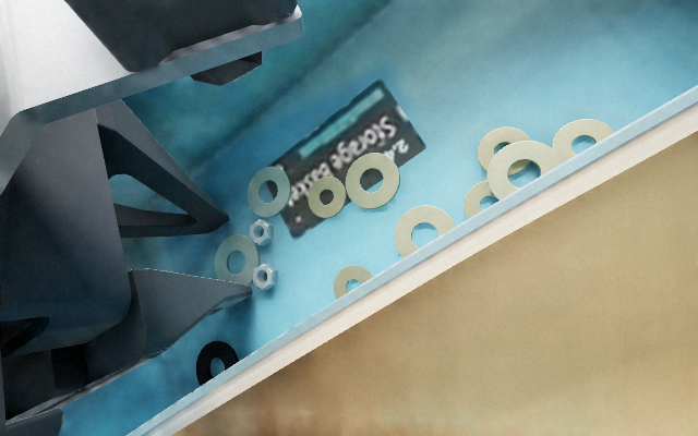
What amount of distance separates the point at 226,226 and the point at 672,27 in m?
0.180

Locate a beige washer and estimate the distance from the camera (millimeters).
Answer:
[352, 182], 138 millimeters

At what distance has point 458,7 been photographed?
13.2 centimetres

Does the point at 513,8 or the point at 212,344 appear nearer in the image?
the point at 513,8

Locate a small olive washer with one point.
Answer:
[314, 204]

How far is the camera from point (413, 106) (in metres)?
0.134

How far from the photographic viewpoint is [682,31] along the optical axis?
0.103 metres

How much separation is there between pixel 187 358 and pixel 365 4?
18.0 centimetres

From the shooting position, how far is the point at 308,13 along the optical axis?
135 millimetres

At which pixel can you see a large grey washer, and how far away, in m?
(248, 245), 0.155 m

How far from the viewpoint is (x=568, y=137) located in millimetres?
109

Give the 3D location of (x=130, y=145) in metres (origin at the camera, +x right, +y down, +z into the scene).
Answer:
(-0.064, -0.021, 0.100)

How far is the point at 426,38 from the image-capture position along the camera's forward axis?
5.33 inches

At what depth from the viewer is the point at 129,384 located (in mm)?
147

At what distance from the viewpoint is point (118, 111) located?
0.100 metres

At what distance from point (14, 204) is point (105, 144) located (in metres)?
0.035

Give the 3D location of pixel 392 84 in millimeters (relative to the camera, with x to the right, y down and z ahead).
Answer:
(18, -55, 139)

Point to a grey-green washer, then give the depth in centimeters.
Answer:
(272, 212), 15.2 centimeters

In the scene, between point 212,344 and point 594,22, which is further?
point 212,344

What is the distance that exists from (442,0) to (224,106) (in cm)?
10.2

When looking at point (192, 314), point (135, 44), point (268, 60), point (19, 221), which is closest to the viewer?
point (135, 44)
